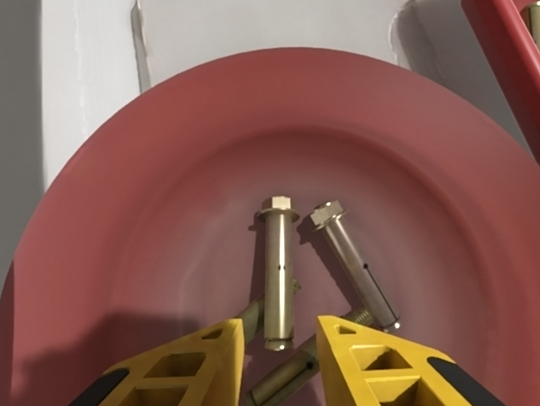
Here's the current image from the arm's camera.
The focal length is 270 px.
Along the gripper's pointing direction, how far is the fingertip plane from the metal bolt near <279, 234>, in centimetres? 2.9
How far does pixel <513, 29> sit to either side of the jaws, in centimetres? right 9.9
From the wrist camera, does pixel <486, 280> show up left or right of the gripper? right
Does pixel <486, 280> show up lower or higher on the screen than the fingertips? higher
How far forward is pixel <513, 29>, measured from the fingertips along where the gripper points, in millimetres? 56
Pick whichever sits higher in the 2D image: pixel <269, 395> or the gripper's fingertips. the gripper's fingertips
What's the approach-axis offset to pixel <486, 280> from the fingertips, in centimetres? 1.5
